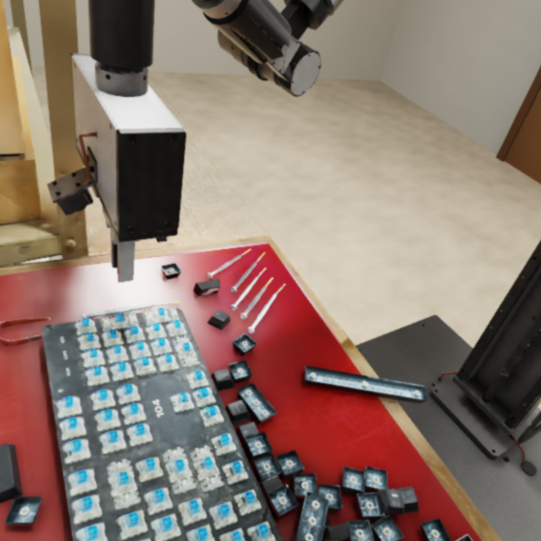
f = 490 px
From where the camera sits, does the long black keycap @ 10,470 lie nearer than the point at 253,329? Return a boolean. True
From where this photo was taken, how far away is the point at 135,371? 41.6 cm.
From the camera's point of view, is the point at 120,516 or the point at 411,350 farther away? The point at 411,350.
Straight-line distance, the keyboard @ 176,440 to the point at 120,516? 6.6 cm.
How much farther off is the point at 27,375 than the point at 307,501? 6.0 cm.
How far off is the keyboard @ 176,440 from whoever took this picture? 37.4 cm.
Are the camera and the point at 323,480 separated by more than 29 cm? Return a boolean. True
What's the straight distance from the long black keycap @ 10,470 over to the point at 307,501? 21.2 cm.
